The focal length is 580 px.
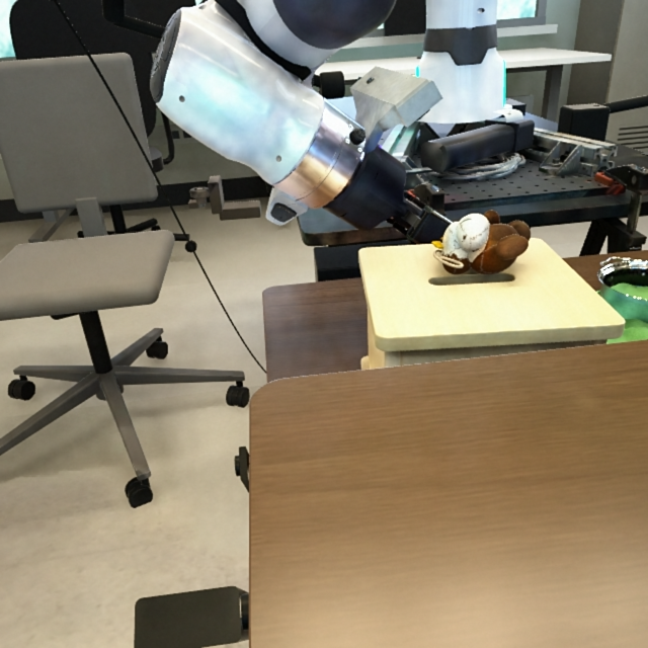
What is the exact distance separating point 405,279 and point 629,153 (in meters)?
0.77

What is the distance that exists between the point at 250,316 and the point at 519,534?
2090 millimetres

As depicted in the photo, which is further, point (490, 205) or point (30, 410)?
point (30, 410)

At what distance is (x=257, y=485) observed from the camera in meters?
0.21

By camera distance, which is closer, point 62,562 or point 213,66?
point 213,66

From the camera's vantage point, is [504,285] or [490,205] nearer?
[504,285]

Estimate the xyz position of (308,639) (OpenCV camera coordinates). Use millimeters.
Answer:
(-4, 88, 162)

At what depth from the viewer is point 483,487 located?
0.21m

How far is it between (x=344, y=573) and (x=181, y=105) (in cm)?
38.1

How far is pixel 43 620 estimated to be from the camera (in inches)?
43.96

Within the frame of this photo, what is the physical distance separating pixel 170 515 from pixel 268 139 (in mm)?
1094

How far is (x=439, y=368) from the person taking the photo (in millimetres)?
276

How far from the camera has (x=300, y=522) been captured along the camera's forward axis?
0.20 metres

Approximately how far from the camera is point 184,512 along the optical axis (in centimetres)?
134.4

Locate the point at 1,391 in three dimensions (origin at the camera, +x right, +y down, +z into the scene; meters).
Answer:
(-1.036, 0.216, 1.871)

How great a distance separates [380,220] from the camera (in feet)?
1.76

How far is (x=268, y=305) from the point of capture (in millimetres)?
640
